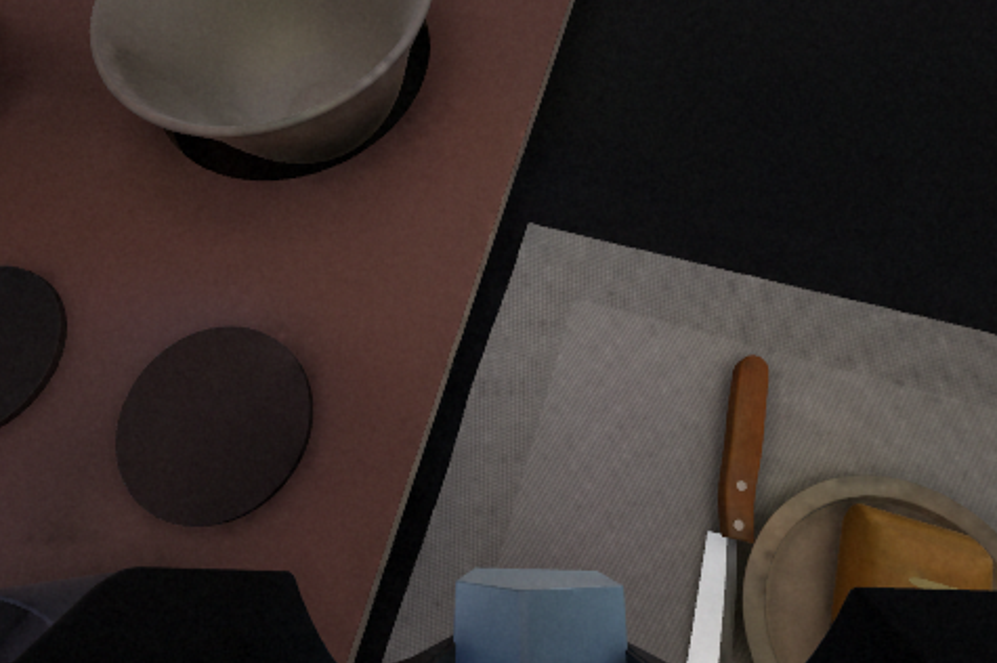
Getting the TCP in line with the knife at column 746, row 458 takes 0.106 m to the right and 0.001 m up.
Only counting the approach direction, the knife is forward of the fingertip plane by 0.112 m.
